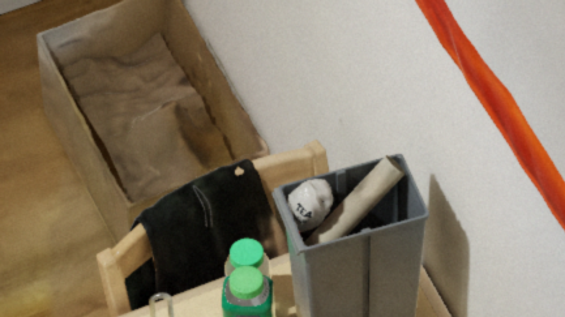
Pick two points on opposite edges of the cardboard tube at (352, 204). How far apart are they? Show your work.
Actual size ≈ 4.4 cm
Opposite edges: (345, 198), (364, 216)
Size in pixels = √((364 − 345)² + (216 − 198)²) = 26 px
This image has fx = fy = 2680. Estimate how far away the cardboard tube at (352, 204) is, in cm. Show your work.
Depth = focal length × actual size / size in pixels = 2680 × 4.4 / 26 = 453.5 cm
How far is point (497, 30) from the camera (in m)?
3.956
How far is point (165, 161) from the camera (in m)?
5.713
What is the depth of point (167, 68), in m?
5.924
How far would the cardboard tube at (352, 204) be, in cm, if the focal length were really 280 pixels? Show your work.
Depth = focal length × actual size / size in pixels = 280 × 4.4 / 26 = 47.4 cm
